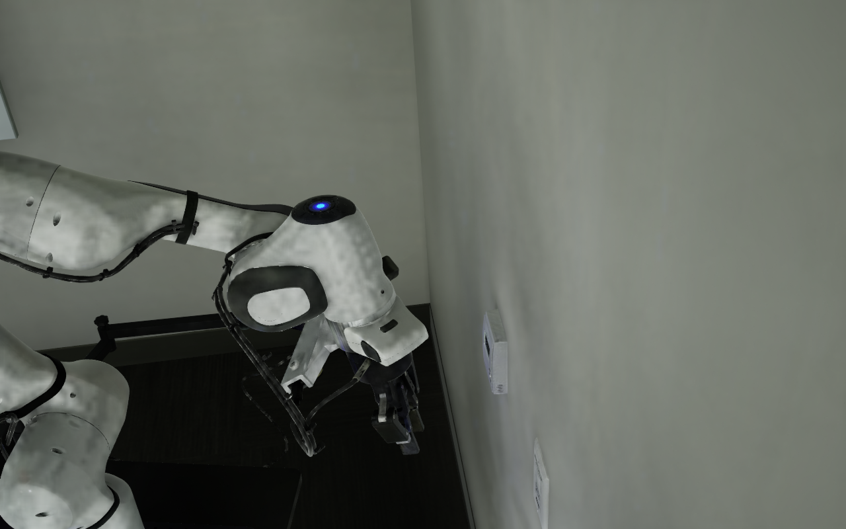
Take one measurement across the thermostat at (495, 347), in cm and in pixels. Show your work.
Actual size ≈ 13.8 cm
Opposite edges: (495, 309), (495, 393)
Apparent size = 393 − 309 = 84 px
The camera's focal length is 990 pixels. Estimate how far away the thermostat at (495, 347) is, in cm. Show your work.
Distance from the camera = focal length × actual size ÷ apparent size = 990 × 13.8 ÷ 84 = 162.6 cm
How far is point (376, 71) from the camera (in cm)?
271.6
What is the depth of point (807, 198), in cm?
47.3
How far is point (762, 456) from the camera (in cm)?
56.6
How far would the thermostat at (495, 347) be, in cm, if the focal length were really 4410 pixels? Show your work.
Distance from the camera = focal length × actual size ÷ apparent size = 4410 × 13.8 ÷ 84 = 724.5 cm
